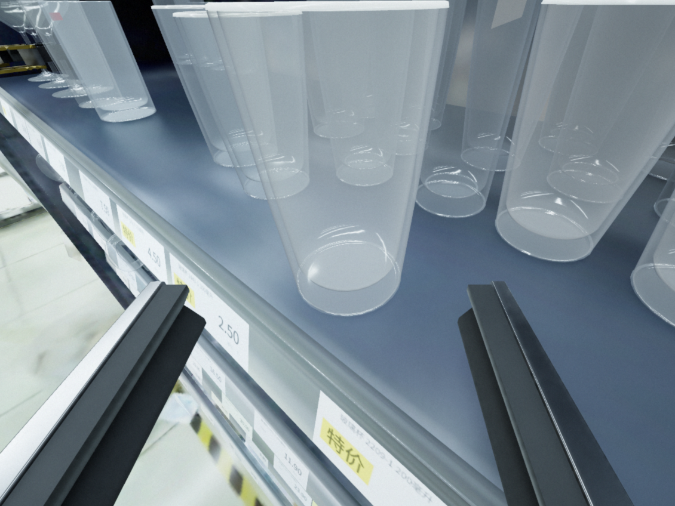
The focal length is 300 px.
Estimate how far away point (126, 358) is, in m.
0.077
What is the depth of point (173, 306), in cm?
9.0
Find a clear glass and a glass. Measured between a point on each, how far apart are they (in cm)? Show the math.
Clear glass: at (318, 107), depth ≈ 8.7 cm
Glass: at (86, 49), depth ≈ 36.3 cm
Difference in the image plane ≈ 37.1 cm
Depth difference = 36.3 - 8.7 = 27.6 cm
Straight-line distance = sqrt(difference in the image plane^2 + depth difference^2) = sqrt(37.1^2 + 27.6^2) = 46.2 cm
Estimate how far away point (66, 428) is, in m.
0.064
